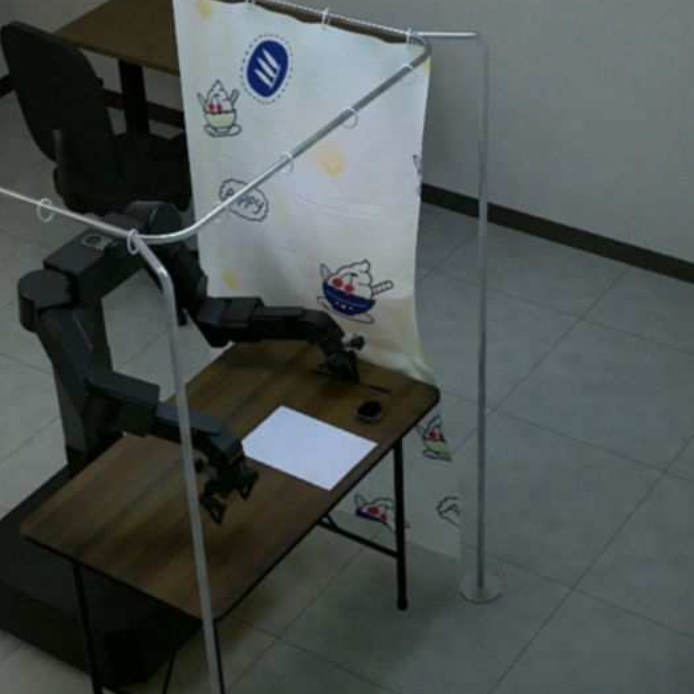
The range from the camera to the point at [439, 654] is 4.7 m.
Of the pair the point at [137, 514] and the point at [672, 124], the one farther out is the point at [672, 124].
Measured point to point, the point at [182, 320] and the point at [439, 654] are 1.8 m apart.
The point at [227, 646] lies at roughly 4.8 m from the camera.
